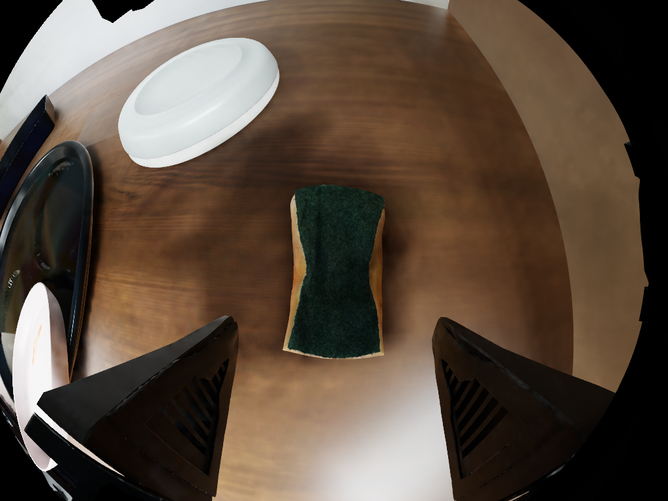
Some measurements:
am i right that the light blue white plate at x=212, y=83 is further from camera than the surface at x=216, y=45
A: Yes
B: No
B

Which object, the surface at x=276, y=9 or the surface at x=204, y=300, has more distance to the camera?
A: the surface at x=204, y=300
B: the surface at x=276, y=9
B

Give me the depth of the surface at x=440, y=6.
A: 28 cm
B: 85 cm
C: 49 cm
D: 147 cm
A

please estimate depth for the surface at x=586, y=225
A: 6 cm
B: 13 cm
B

